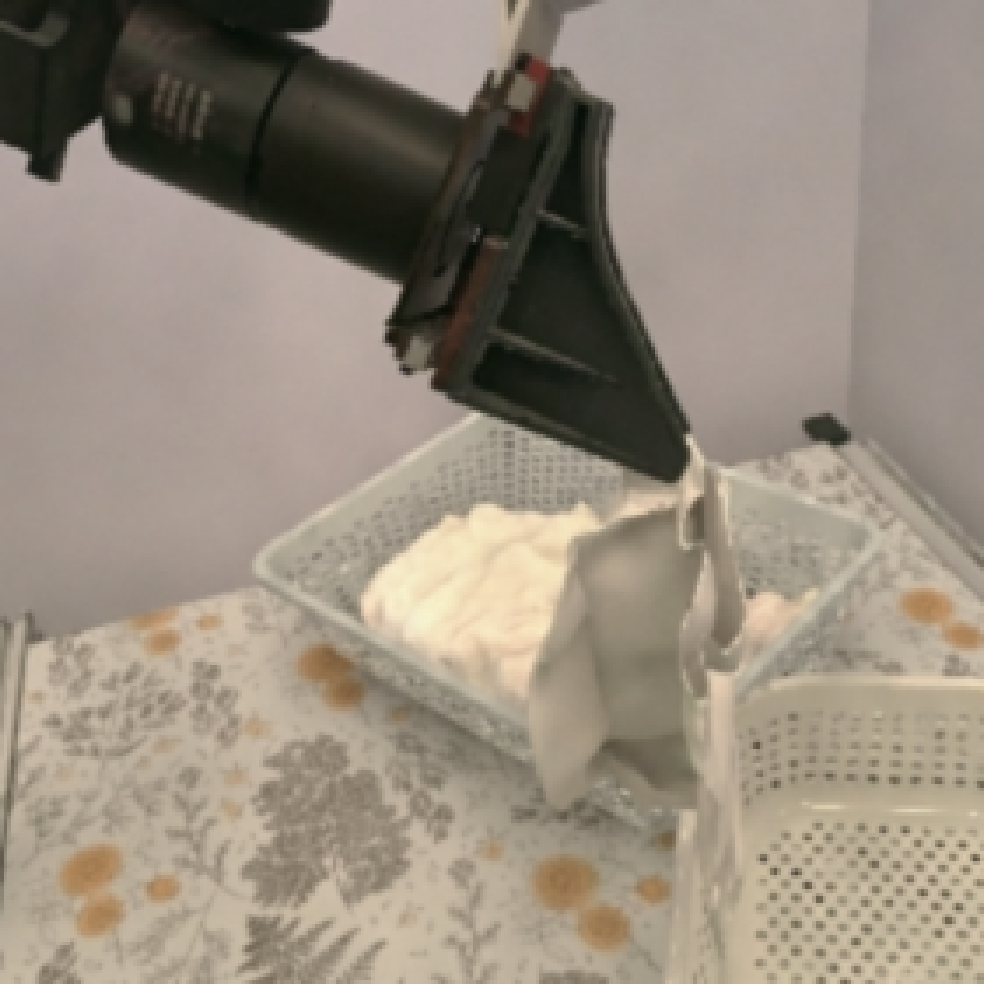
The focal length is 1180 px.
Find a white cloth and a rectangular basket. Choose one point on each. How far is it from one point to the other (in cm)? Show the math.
White cloth: at (656, 667), depth ≈ 47.3 cm
Rectangular basket: at (295, 544), depth ≈ 84.8 cm
Difference in the image plane ≈ 24.4 cm
Depth difference = 84.8 - 47.3 = 37.5 cm
Total distance = √(difference in the image plane² + depth difference²) = √(24.4² + 37.5²) = 44.7 cm
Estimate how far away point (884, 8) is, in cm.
88.3
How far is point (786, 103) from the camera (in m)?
0.924
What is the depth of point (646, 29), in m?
0.860
